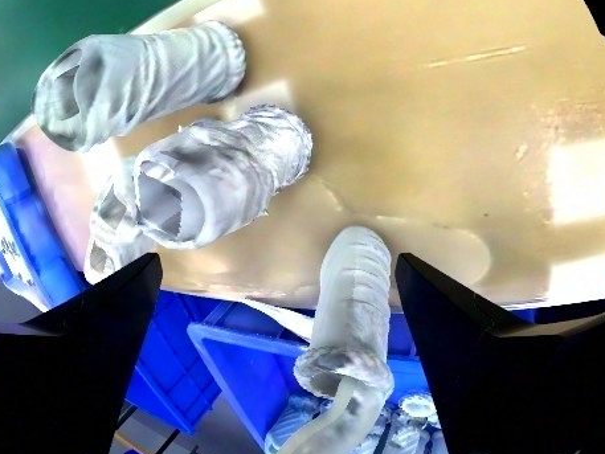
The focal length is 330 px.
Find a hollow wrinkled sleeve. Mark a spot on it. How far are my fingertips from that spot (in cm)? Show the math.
Where the fingertips would meet: at (278, 268), depth ≈ 11.4 cm
Hollow wrinkled sleeve: at (241, 171), depth ≈ 16.6 cm
Forward = object depth - fingertip depth = 16.6 - 11.4 = 5.2 cm
Right of the fingertips ≈ -1.9 cm
Down from the fingertips ≈ -3.7 cm
Straight-line distance = √(forward² + right² + down²) = √(5.2² + (-1.9)² + (-3.7)²) = 6.7 cm
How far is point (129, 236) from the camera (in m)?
0.198
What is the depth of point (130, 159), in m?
0.210
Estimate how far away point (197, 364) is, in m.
0.899
